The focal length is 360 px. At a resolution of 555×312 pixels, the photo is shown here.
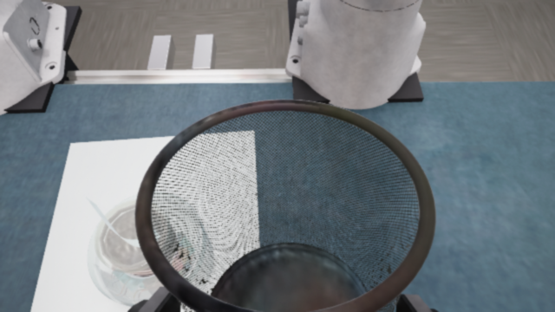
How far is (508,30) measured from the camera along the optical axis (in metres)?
1.597

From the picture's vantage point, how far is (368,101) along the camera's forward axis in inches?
18.39

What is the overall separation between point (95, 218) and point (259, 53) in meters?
1.257

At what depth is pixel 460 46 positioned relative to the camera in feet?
5.097

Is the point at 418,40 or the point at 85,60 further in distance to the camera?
the point at 85,60

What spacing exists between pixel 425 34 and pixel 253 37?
2.468 ft

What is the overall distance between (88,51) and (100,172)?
136.6 cm

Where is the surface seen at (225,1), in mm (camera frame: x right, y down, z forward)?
(-248, -731, 1717)

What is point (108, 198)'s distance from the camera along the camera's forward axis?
1.370 feet

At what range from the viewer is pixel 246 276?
7.59 inches

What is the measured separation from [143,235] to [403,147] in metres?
0.085

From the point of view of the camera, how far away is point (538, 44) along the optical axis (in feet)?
5.095

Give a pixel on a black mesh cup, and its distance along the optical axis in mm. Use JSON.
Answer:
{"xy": [281, 268], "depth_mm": 196}

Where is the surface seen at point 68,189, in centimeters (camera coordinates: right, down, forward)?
(-24.3, 3.9, 42.3)

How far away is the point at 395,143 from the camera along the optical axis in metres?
0.124

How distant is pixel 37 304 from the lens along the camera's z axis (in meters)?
0.361

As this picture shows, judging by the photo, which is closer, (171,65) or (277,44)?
(171,65)

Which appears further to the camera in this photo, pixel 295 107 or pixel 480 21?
pixel 480 21
